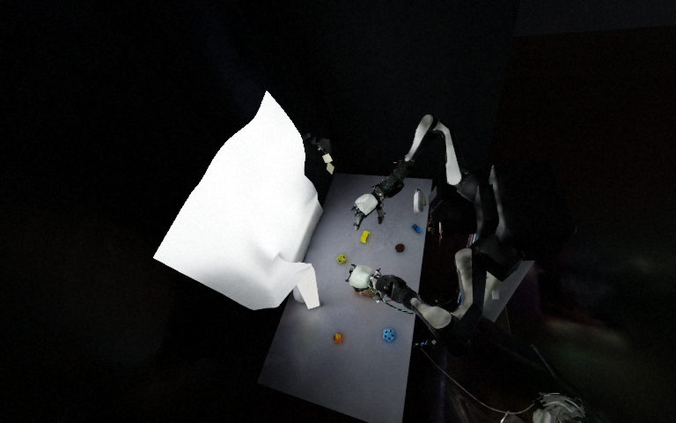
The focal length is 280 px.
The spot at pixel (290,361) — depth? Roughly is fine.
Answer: approximately 47 inches
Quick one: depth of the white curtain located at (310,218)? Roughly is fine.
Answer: approximately 59 inches
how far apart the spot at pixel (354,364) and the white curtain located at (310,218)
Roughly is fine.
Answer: approximately 28 inches
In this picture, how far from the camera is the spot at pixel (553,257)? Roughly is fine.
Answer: approximately 34 inches
